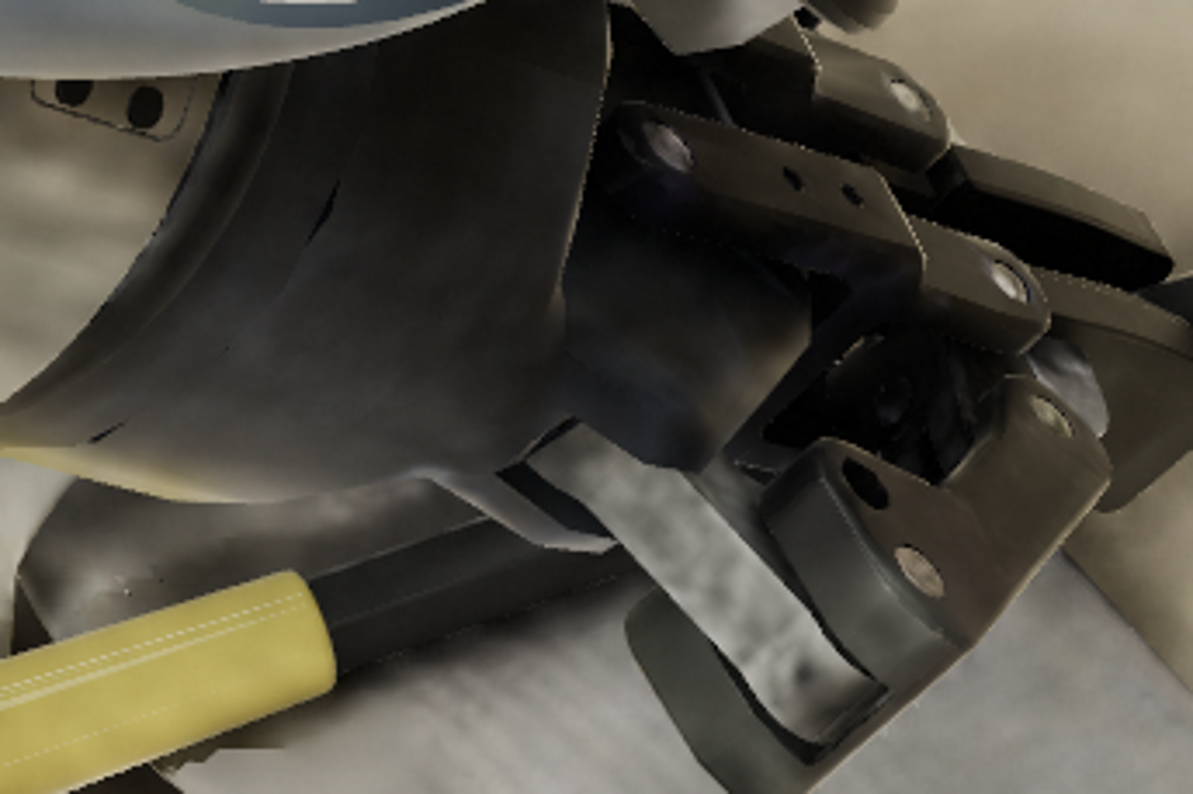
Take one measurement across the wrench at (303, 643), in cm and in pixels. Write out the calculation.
Physical size: about 1.3 cm
Opposite edges: (276, 572), (323, 693)
Size in pixels = sqrt((323 - 276)^2 + (693 - 572)^2) = 130 px
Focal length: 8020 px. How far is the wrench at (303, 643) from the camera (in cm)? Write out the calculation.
Depth = focal length * physical size / size in pixels = 8020 * 1.3 / 130 = 80.2 cm
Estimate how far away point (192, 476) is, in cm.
70.0
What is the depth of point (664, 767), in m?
0.791
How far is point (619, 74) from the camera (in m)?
0.748
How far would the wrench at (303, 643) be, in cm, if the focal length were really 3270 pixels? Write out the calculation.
Depth = focal length * physical size / size in pixels = 3270 * 1.3 / 130 = 32.7 cm
